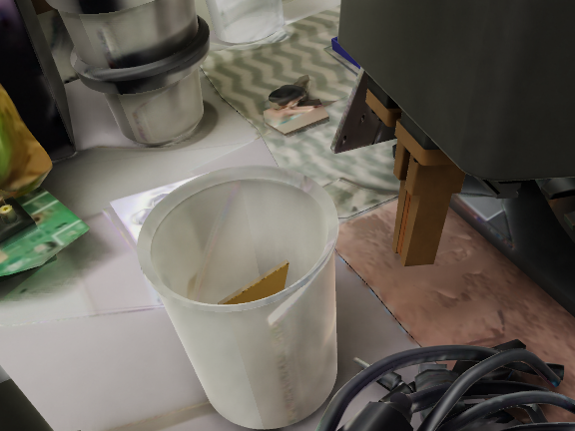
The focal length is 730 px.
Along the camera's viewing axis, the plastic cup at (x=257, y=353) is 28.9 centimetres out.
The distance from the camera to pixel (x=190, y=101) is 50.2 centimetres.
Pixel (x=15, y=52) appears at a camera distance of 46.0 centimetres.
